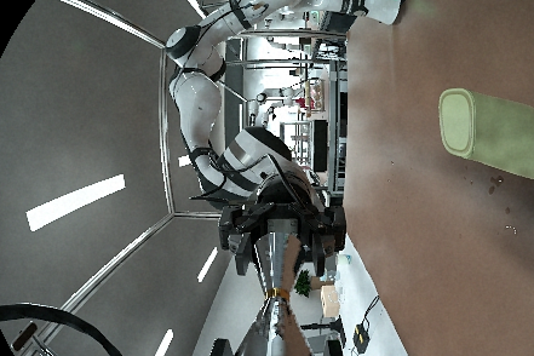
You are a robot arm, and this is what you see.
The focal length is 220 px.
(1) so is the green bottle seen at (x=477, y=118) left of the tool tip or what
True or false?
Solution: False
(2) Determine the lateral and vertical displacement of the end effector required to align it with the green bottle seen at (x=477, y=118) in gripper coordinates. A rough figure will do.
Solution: 13 cm to the right; 12 cm up
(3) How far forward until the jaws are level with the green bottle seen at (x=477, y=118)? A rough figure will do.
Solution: ~4 cm
